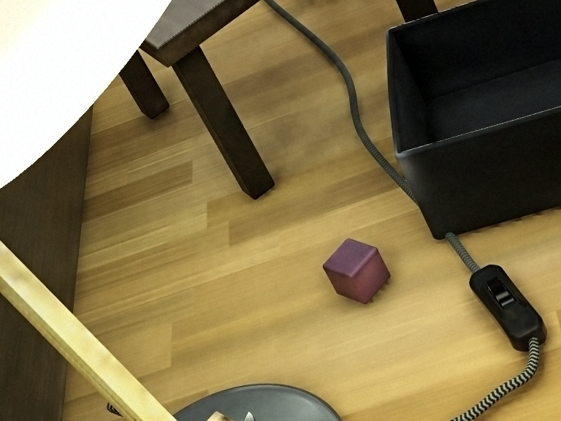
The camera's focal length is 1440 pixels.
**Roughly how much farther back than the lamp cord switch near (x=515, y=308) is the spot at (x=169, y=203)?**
9.1 in.

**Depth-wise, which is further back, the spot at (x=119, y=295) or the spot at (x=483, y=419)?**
The spot at (x=119, y=295).

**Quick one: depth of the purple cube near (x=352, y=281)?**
32.9 in.

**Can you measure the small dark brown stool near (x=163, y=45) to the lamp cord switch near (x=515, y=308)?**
10.5 in.

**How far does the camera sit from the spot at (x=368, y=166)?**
37.1 in.

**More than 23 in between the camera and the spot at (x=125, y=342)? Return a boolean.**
True

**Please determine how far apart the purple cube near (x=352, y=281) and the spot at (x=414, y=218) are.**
3.0 in.

